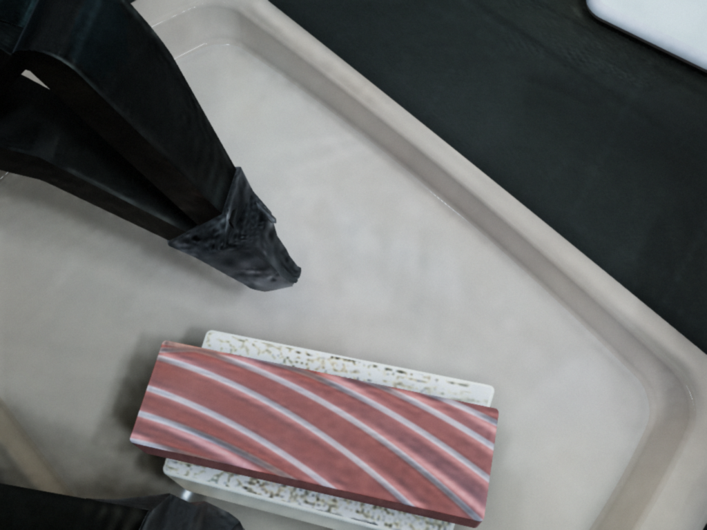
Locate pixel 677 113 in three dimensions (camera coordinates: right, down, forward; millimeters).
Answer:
(101, -47, 247)

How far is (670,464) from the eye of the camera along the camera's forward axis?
19.2cm

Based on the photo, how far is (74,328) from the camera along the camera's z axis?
0.220 meters

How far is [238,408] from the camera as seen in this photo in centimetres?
17.2

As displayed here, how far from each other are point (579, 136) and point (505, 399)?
8.9 centimetres

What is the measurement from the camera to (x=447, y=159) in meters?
0.229

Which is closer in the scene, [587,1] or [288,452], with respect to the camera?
[288,452]

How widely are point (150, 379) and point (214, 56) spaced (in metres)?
0.125

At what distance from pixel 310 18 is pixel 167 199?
11.9 cm

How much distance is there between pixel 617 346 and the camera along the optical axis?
210 mm

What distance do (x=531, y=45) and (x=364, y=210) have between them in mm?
84

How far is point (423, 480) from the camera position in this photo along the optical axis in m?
0.164

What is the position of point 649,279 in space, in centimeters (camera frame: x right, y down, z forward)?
(8.3, 0.4, 22.4)

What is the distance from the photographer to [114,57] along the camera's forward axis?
0.140 metres

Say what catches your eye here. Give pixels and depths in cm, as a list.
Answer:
- toy salmon slice [382, 462]: 16.6 cm

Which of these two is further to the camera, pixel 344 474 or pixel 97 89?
pixel 344 474

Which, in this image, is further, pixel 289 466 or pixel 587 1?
pixel 587 1

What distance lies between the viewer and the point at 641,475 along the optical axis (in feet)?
0.639
